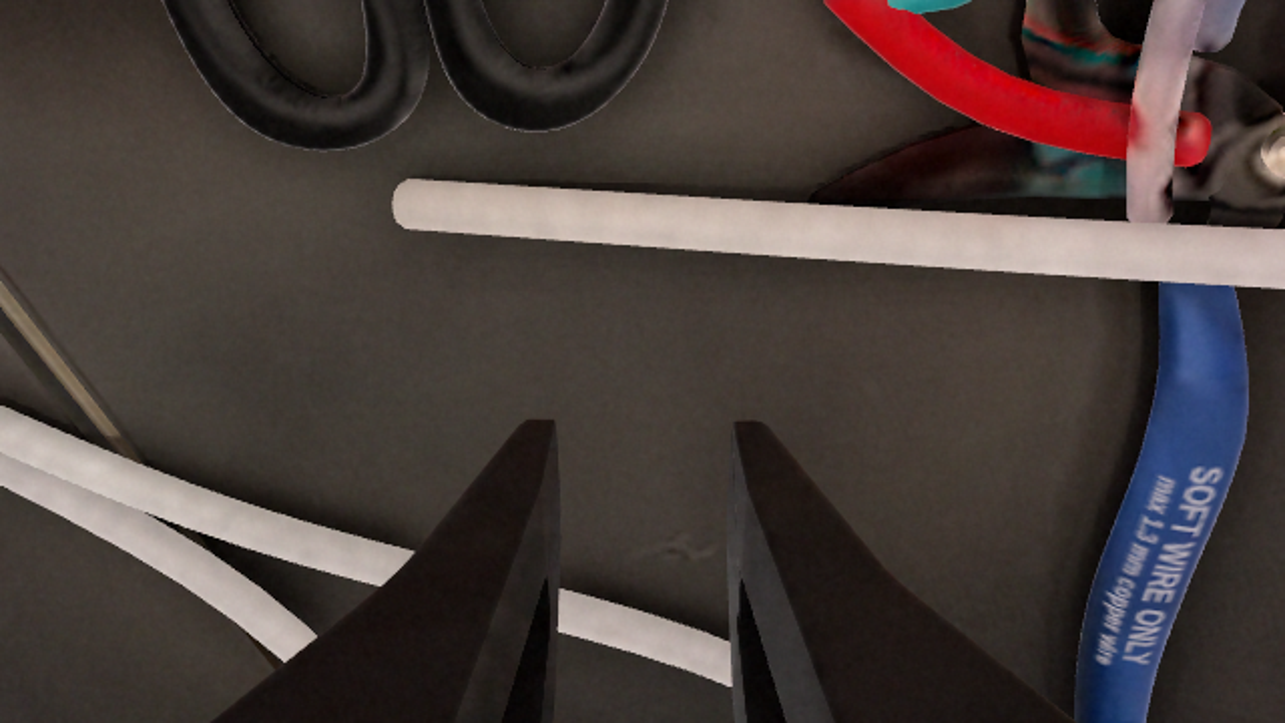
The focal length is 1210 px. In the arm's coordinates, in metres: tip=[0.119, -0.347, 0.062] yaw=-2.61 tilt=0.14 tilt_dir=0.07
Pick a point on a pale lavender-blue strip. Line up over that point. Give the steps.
Pale lavender-blue strip: at (1213, 13)
Where the gripper would land: (687, 247)
Offset right in the image ≈ 0.055 m
Offset up in the image ≈ 0.033 m
Image right, in the arm's axes = (cos(yaw), sin(yaw)) = (cos(-2.61), sin(-2.61)) = (-0.862, -0.507)
Image up, in the arm's axes = (-sin(yaw), cos(yaw)) = (0.507, -0.862)
Move = offset right × image right + offset up × image up = 0.055 × (-0.862, -0.507) + 0.033 × (0.507, -0.862) = (-0.031, -0.056) m
Goal = tip + move = (0.119, -0.347) + (-0.031, -0.056) = (0.088, -0.403) m
Length of the move = √((-0.031)² + (-0.056)²) = 0.064 m
Lined up to begin with (within 0.02 m)? 0.064 ≥ 0.02, so no
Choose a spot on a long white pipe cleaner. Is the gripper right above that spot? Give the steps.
Long white pipe cleaner: at (719, 221)
Where the gripper would land: (687, 247)
Offset right in the image ≈ 0.003 m
Offset up in the image ≈ 0.004 m
Image right, in the arm's axes = (cos(yaw), sin(yaw)) = (cos(-2.61), sin(-2.61)) = (-0.862, -0.507)
Image up, in the arm's axes = (-sin(yaw), cos(yaw)) = (0.507, -0.862)
Move = offset right × image right + offset up × image up = 0.003 × (-0.862, -0.507) + 0.004 × (0.507, -0.862) = (-0.001, -0.005) m
Goal = tip + move = (0.119, -0.347) + (-0.001, -0.005) = (0.118, -0.352) m
Length of the move = √((-0.001)² + (-0.005)²) = 0.005 m
Lined up (within 0.02 m)? 0.005 < 0.02, so yes
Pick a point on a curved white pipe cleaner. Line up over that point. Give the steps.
Curved white pipe cleaner: at (35, 456)
Where the gripper would land: (687, 247)
Offset right in the image ≈ -0.104 m
Offset up in the image ≈ -0.046 m
Image right, in the arm's axes = (cos(yaw), sin(yaw)) = (cos(-2.61), sin(-2.61)) = (-0.862, -0.507)
Image up, in the arm's axes = (-sin(yaw), cos(yaw)) = (0.507, -0.862)
Move = offset right × image right + offset up × image up = -0.104 × (-0.862, -0.507) + (-0.046) × (0.507, -0.862) = (0.066, 0.092) m
Goal = tip + move = (0.119, -0.347) + (0.066, 0.092) = (0.185, -0.255) m
Length of the move = √(0.066² + 0.092²) = 0.113 m
Lined up to begin with (within 0.02 m)? 0.113 ≥ 0.02, so no
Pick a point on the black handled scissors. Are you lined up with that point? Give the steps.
Black handled scissors: at (521, 97)
Where the gripper would land: (687, 247)
Offset right in the image ≈ -0.021 m
Offset up in the image ≈ 0.017 m
Image right, in the arm's axes = (cos(yaw), sin(yaw)) = (cos(-2.61), sin(-2.61)) = (-0.862, -0.507)
Image up, in the arm's axes = (-sin(yaw), cos(yaw)) = (0.507, -0.862)
Move = offset right × image right + offset up × image up = -0.021 × (-0.862, -0.507) + 0.017 × (0.507, -0.862) = (0.027, -0.004) m
Goal = tip + move = (0.119, -0.347) + (0.027, -0.004) = (0.146, -0.351) m
Length of the move = √(0.027² + (-0.004)²) = 0.027 m
Lined up (within 0.02 m)? 0.027 ≥ 0.02, so no
